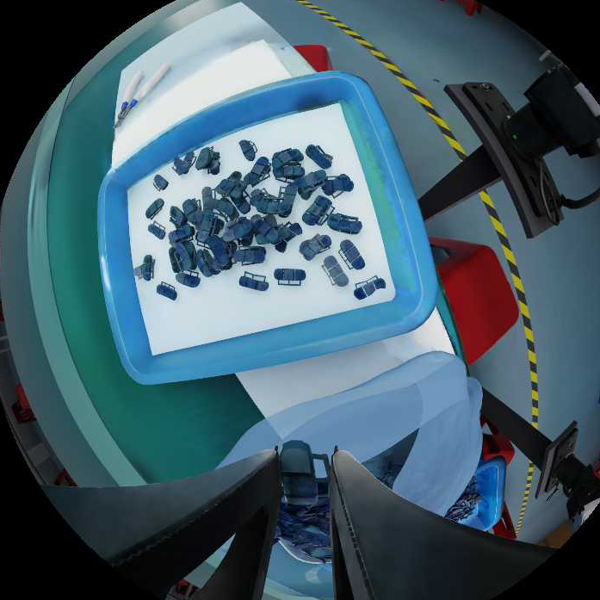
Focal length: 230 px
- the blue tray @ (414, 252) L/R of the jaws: right
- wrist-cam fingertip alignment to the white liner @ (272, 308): 4.2 centimetres left / 5.1 centimetres up
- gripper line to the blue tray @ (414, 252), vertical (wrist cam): 9.2 centimetres up
